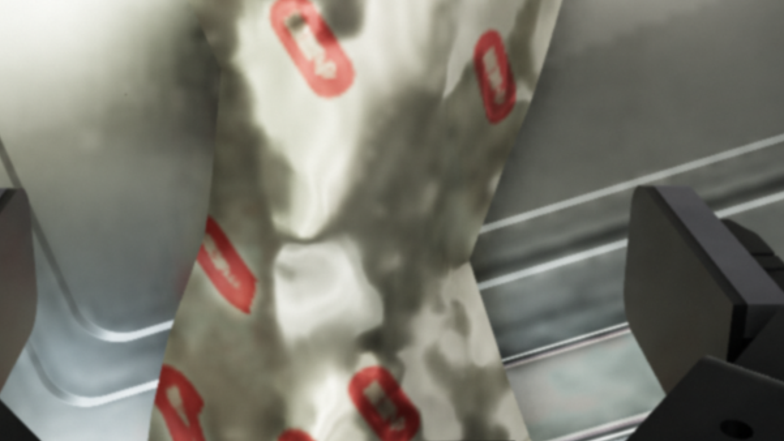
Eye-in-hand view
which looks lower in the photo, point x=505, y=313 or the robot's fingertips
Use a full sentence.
In the photo, point x=505, y=313 appears lower than the robot's fingertips.
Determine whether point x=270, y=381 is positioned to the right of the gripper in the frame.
no
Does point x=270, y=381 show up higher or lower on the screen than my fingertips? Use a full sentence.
In the image, point x=270, y=381 appears lower than the fingertips.
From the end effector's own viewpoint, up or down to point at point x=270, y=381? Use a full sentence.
For pointing at point x=270, y=381, the required shift in the wrist image is down.
